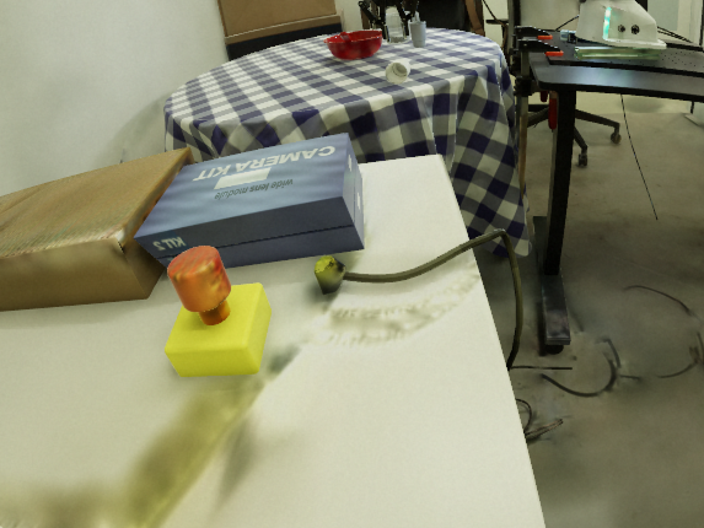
Report the depth value at the cord seen at (x=401, y=278).
It's about 365 millimetres away.
Distance from camera to the emergency stop button seen at (x=219, y=343): does it exceed 200 millimetres? Yes or no?
Yes
Which of point (x=146, y=147) and the blue carton seen at (x=219, y=203) is the camera farther from?
Farther: point (x=146, y=147)
Please tell me the depth of the red bowl seen at (x=343, y=49) as seen from the camera.
Depth: 1049 millimetres.
distance from camera to point (x=277, y=49)?
I'd say 1420 millimetres.
Distance, the blue carton seen at (x=219, y=203) to the cord seen at (x=401, y=278)?
roughly 181 millimetres
